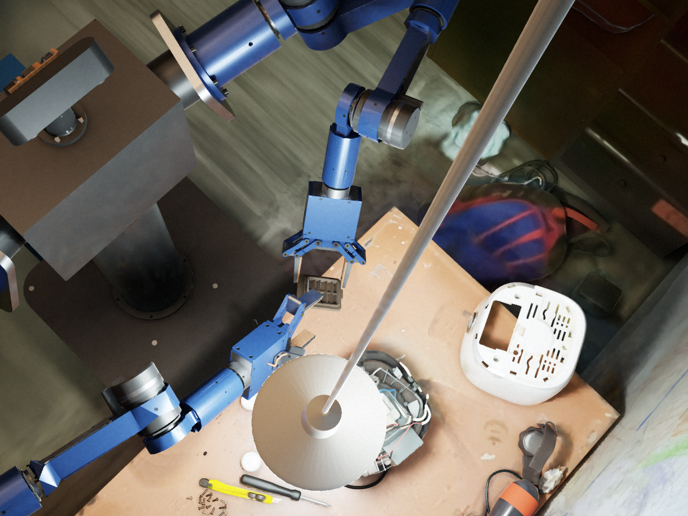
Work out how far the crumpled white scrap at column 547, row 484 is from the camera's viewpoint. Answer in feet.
5.2 feet

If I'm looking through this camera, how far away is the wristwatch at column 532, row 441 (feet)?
5.3 feet

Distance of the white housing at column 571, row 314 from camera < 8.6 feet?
yes

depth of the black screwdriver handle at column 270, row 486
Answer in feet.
5.1 feet

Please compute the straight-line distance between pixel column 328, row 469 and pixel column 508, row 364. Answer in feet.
2.3 feet

